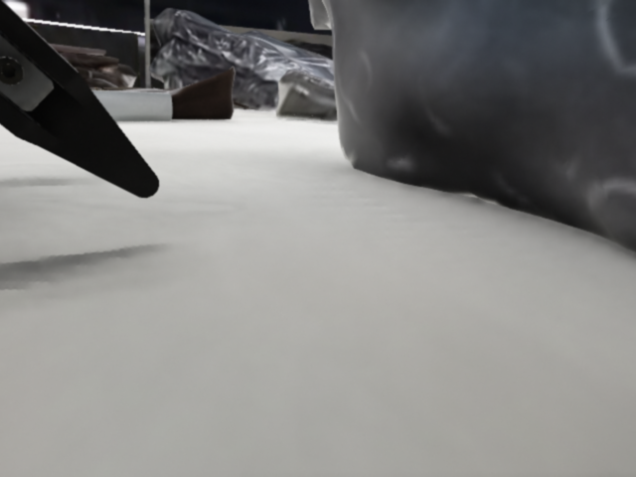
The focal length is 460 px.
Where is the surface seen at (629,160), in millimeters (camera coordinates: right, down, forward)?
(97, -24, 145)

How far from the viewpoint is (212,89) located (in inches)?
26.77

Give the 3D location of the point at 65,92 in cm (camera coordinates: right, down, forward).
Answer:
(-6.0, -3.5, 10.7)

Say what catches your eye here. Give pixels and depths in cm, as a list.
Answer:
- brown handbag (167, 102): 61.8 cm

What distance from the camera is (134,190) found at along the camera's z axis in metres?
0.125

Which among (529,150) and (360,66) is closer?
(529,150)

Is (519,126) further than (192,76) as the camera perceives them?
No

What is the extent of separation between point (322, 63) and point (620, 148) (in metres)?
1.408

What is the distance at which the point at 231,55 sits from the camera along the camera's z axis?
4.024 feet

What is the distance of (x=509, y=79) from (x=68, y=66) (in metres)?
0.157

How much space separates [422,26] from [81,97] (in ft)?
0.546

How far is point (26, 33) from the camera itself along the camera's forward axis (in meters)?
0.096

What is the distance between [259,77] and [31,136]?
45.48 inches

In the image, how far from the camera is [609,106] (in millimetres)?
151

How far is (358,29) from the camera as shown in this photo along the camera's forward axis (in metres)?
0.252

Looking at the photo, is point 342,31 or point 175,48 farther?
point 175,48

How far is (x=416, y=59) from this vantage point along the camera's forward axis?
0.224 meters

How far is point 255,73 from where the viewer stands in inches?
46.81
